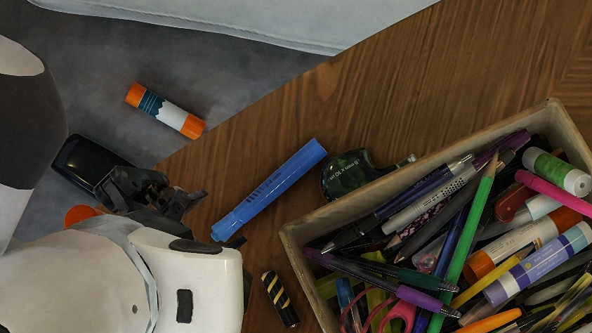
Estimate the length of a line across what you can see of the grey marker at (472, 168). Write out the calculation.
Real size ≈ 13.6 cm
Opposite edges: (382, 230), (527, 131)
Size in the image = √((527 − 382)² + (230 − 131)²) = 176 px
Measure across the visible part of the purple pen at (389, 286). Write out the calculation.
Real size ≈ 13.9 cm
Opposite edges: (302, 250), (460, 316)
Size in the image = √((460 − 302)² + (316 − 250)²) = 171 px
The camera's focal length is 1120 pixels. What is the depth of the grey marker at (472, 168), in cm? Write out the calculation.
Depth = focal length × real size ÷ size in the image = 1120 × 13.6 ÷ 176 = 86.5 cm
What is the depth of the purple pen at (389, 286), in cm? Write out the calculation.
Depth = focal length × real size ÷ size in the image = 1120 × 13.9 ÷ 171 = 91.0 cm
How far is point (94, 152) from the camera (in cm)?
141.6
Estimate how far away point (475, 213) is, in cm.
86.0
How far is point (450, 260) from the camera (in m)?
0.876
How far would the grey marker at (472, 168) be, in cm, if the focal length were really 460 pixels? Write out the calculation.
Depth = focal length × real size ÷ size in the image = 460 × 13.6 ÷ 176 = 35.5 cm
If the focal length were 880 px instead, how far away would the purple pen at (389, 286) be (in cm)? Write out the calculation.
Depth = focal length × real size ÷ size in the image = 880 × 13.9 ÷ 171 = 71.5 cm
